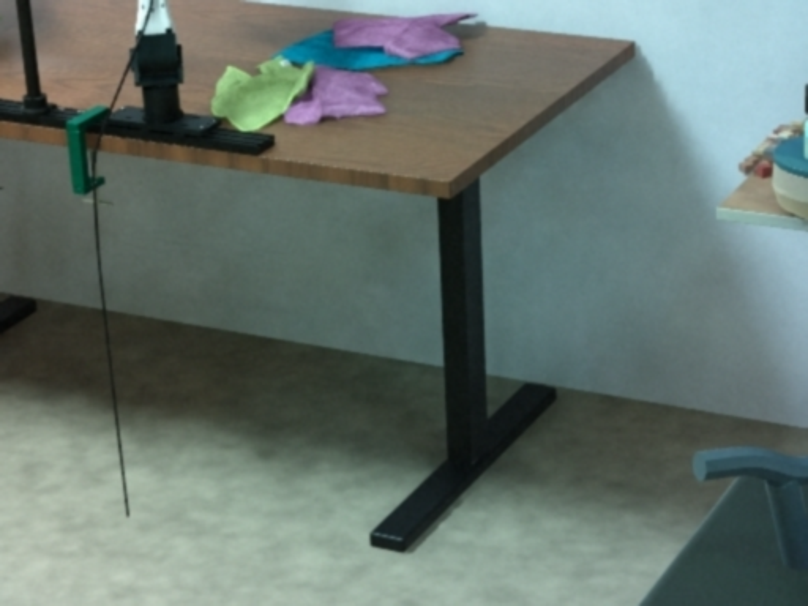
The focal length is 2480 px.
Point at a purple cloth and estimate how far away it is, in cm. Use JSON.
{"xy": [420, 30], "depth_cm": 460.1}
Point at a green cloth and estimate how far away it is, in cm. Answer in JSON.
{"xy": [273, 92], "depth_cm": 439.1}
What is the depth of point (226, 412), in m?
4.940
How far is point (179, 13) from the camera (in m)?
4.918
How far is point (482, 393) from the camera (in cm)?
460.8
